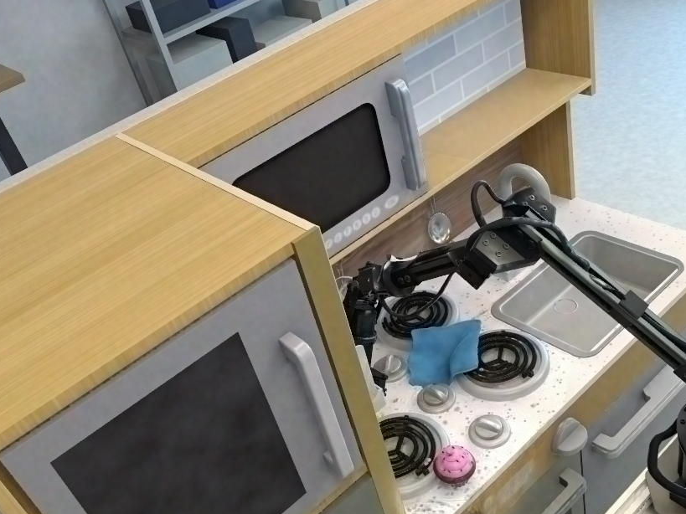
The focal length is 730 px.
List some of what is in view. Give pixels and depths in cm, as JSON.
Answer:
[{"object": "panel knob", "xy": [564, 444], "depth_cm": 96.9}, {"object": "freezer door", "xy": [104, 471], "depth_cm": 53.0}, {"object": "metal ladle", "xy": [440, 228], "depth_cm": 126.2}, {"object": "blue cloth", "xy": [455, 341], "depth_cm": 107.4}, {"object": "pink cupcake", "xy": [459, 460], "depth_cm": 86.7}]

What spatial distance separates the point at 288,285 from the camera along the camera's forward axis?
1.925 feet

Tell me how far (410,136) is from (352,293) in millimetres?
208

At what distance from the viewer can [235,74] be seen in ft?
3.042

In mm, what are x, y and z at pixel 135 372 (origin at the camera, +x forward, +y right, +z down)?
(521, -148, 82)

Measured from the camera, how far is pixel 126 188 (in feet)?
2.396

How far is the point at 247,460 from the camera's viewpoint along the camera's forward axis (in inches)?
24.40

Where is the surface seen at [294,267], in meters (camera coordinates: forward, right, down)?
(0.585, -0.039, 0.008)

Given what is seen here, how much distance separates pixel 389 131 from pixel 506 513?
52.0cm

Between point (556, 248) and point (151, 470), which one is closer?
point (151, 470)

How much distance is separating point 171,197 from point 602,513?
885 mm

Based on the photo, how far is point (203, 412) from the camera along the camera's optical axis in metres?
0.572

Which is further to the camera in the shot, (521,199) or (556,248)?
(521,199)

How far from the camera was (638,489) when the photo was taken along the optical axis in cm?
74.0

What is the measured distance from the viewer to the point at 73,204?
28.73 inches

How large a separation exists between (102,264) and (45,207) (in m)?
0.164

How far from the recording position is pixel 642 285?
118.8 cm
